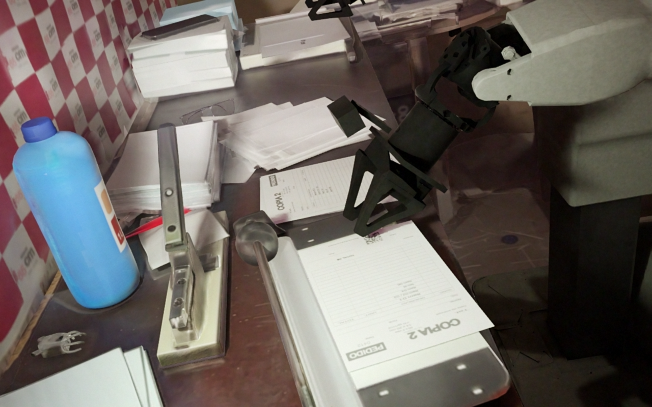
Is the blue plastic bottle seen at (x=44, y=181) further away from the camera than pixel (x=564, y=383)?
nope

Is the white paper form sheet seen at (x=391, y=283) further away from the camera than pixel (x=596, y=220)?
nope

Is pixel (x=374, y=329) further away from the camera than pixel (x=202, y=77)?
nope

